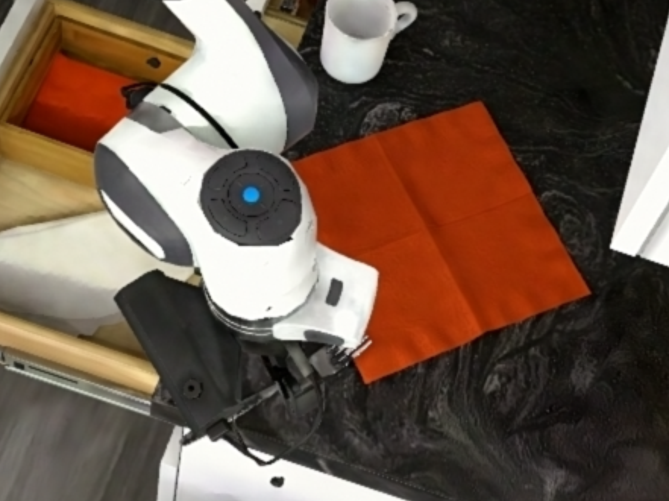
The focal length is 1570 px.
**Question:** 3 metres: is the spot at (x=511, y=240) farther than that from the camera? Answer yes or no.
**Answer:** No

**Question:** What's the depth to the white mug at (x=351, y=26)? Answer in a sentence.
**Answer:** The camera is separated from the white mug at (x=351, y=26) by 1.64 metres.

**Question:** Estimate the depth separation of the spot at (x=639, y=34) relative to the spot at (x=460, y=498). Answer in a sentence.
**Answer:** The depth of the spot at (x=639, y=34) minus the depth of the spot at (x=460, y=498) comes out to 0.28 metres.

**Question:** What's the camera depth reading for the spot at (x=565, y=254)? Answer in a sentence.
**Answer:** The spot at (x=565, y=254) sits 1.56 metres from the camera.

**Question:** Looking at this photo, what's the depth of the wooden box at (x=129, y=53)? Answer in a sentence.
**Answer:** From where the picture was taken, the wooden box at (x=129, y=53) is about 1.74 metres away.

